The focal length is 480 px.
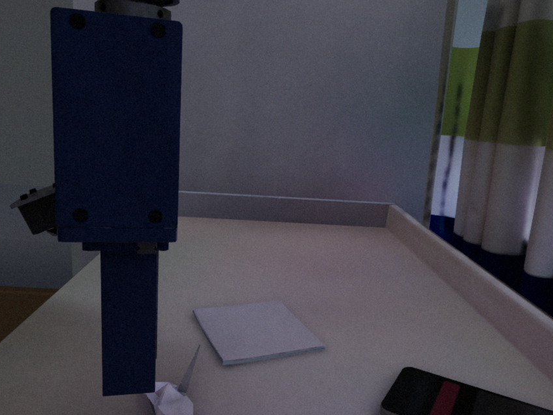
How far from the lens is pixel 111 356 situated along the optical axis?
0.822 ft

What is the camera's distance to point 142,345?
0.829 ft

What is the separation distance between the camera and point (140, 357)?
0.833 ft

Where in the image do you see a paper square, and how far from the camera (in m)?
[282,353], 0.427 m

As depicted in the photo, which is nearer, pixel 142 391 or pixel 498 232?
pixel 142 391

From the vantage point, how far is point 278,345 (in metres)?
0.44

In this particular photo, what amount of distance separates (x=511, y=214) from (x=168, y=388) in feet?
1.92

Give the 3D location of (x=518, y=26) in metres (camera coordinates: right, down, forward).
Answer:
(0.345, -0.257, 0.666)

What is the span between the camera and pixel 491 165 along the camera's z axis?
0.74m

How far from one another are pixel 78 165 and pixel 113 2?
0.09 meters

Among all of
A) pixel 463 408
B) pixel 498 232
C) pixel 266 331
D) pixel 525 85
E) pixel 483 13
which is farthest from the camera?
pixel 483 13

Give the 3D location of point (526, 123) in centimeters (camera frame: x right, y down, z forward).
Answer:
(36.1, -12.1, 67.6)

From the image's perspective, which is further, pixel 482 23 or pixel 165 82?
pixel 482 23

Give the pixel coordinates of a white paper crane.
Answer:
[160,402]

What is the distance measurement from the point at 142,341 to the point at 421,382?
23.8 centimetres

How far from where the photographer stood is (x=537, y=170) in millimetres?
702

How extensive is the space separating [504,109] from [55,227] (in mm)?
655

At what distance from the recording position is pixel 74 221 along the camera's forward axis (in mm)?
178

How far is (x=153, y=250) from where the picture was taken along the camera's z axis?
0.19 m
